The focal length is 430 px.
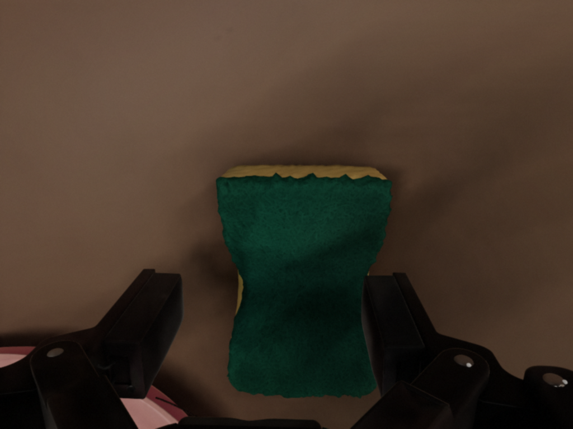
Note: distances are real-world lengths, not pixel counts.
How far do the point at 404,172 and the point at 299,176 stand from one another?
5.3cm

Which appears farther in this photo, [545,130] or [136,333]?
[545,130]

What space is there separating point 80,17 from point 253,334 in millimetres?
151

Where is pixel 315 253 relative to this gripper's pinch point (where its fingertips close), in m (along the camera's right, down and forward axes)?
(0.017, -0.012, 0.001)

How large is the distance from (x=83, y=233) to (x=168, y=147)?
61 mm

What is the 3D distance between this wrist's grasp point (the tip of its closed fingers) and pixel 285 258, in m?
0.011

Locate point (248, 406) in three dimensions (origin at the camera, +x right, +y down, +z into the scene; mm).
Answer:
(-21, 104, 235)

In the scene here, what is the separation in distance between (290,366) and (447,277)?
85mm

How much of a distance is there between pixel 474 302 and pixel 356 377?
0.233ft

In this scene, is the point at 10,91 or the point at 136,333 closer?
the point at 136,333

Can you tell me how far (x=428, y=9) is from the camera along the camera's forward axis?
173mm

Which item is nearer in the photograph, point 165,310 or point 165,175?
point 165,310

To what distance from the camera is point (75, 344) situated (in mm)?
112

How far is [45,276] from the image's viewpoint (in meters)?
0.215

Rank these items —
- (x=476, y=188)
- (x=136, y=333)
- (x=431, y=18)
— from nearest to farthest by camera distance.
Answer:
1. (x=136, y=333)
2. (x=431, y=18)
3. (x=476, y=188)

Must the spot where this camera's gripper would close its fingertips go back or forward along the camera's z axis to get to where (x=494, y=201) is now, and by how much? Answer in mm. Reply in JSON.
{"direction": "forward", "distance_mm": 20}

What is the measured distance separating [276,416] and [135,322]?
0.138 meters

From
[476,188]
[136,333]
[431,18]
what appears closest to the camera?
[136,333]

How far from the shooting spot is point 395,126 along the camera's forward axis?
0.187m

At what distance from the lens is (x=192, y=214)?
0.664ft

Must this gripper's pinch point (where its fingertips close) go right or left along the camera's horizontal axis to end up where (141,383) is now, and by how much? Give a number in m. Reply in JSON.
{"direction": "left", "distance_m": 0.037}

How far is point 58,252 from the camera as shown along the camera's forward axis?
0.692ft

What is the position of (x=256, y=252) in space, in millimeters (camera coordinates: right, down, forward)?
(-12, 16, 177)

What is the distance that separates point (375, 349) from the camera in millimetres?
126

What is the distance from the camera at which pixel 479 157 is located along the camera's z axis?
0.190 m

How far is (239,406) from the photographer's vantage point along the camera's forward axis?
0.770 feet

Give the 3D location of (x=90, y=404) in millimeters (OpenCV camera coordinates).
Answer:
(-40, 39, 88)
